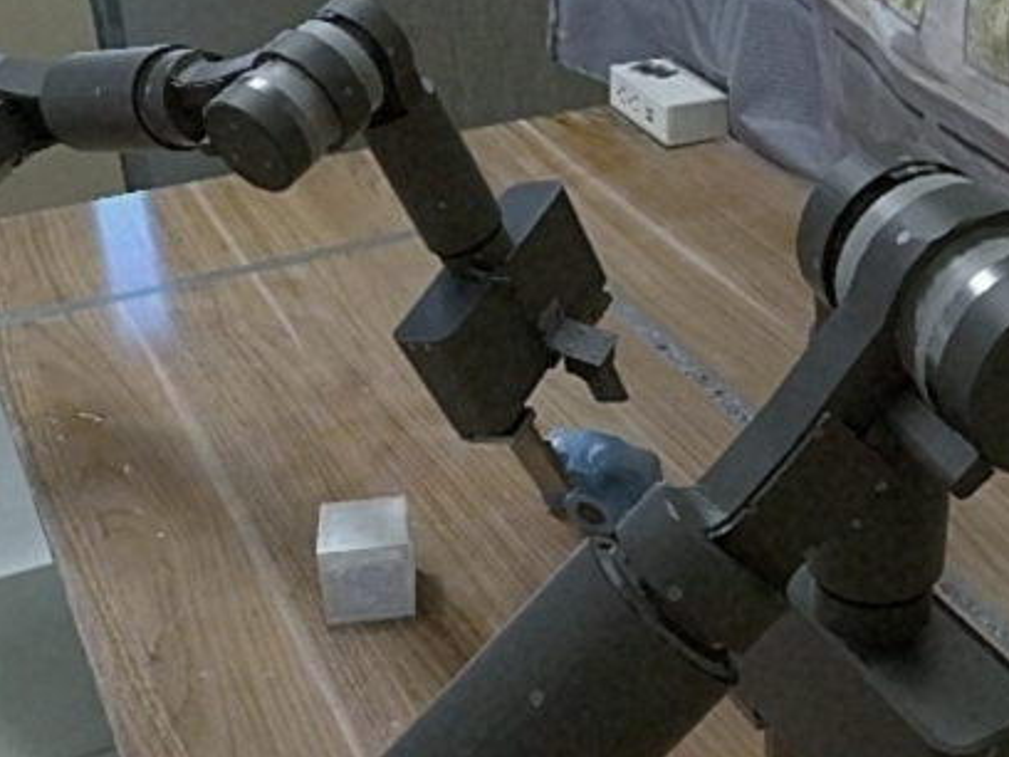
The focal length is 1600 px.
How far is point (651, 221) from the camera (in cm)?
145.8
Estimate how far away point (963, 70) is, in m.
1.185
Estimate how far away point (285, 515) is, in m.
1.049
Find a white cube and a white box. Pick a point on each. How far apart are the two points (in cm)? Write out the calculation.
White cube: pixel (374, 550), depth ≈ 93.0 cm
White box: pixel (661, 92), depth ≈ 162.0 cm
Difference across the image ≈ 40.3 cm
Depth difference = 162.0 - 93.0 = 69.0 cm
Distance = √(difference across the image² + depth difference²) = √(40.3² + 69.0²) = 79.9 cm
